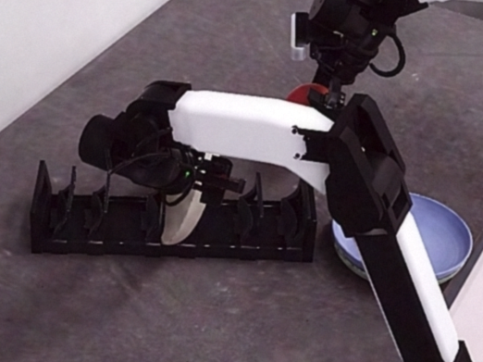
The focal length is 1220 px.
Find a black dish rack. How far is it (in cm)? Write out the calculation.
Position in the image: (92, 218)
Endpoints: (30, 206), (317, 218)
Span in pixels = √((317 − 30)² + (218 − 206)²) = 287 px
Actual span ≈ 40.8 cm
Depth = focal length × actual span / span in pixels = 1220 × 40.8 / 287 = 173.4 cm
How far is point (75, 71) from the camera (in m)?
2.13
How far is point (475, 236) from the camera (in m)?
1.76
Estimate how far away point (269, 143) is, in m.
1.29
